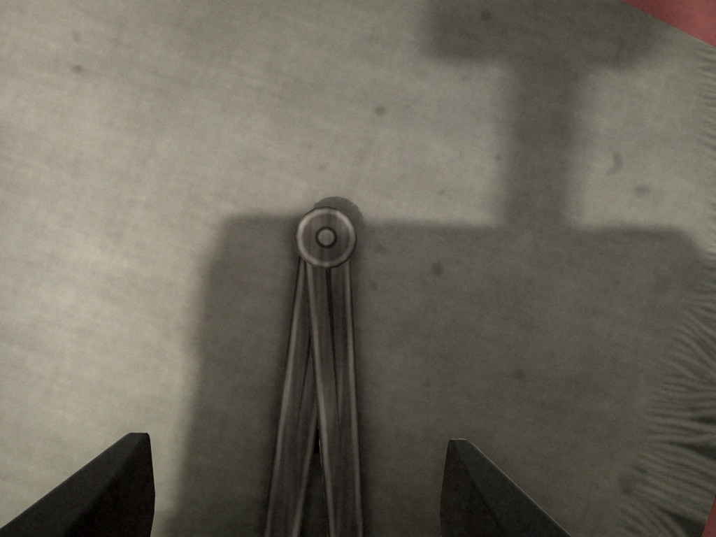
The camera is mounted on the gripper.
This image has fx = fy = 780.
Give the 3D distance separating the point at (x=610, y=245) and the point at (x=493, y=194).
2.6cm
Tell me the distance from the camera to the point at (x=106, y=29).
15.6cm
What's the camera's distance to the point at (x=610, y=245)?
15.8cm
